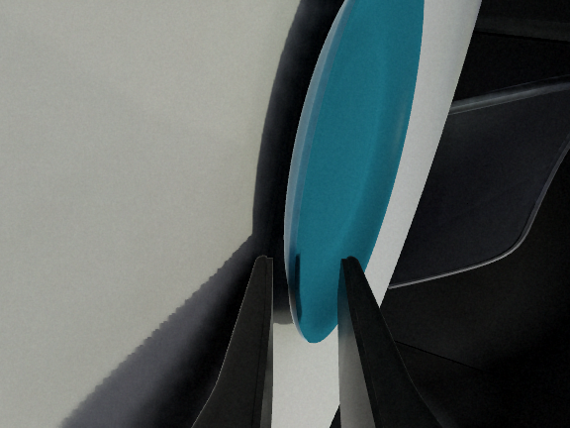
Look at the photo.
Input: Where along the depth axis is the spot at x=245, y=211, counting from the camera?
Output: About 8.5 cm
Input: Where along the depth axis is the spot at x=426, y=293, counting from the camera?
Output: About 191.1 cm
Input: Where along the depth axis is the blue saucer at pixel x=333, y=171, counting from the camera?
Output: About 12.1 cm
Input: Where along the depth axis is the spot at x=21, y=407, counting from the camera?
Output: About 4.8 cm
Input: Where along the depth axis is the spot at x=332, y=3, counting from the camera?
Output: About 9.8 cm
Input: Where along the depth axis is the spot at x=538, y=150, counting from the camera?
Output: About 61.0 cm
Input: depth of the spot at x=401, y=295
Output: About 200.4 cm
